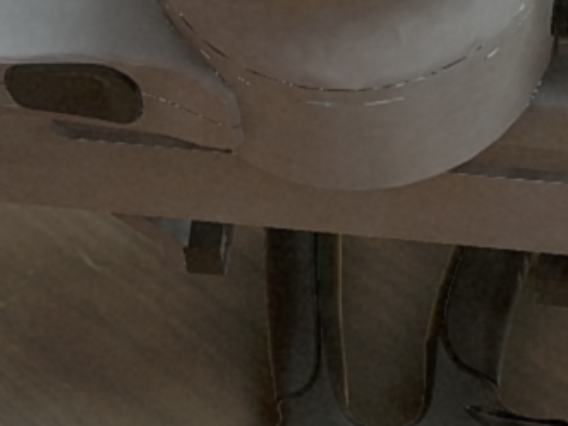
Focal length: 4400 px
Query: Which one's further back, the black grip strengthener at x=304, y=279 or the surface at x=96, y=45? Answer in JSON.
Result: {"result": "black grip strengthener at x=304, y=279"}
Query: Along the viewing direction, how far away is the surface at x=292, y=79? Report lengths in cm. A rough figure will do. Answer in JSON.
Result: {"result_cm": 93}
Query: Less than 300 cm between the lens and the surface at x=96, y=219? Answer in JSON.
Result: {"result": true}
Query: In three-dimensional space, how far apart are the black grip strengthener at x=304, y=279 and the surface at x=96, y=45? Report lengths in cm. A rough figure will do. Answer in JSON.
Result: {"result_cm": 16}
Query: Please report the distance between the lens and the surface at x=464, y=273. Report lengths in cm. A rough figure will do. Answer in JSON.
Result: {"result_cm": 110}
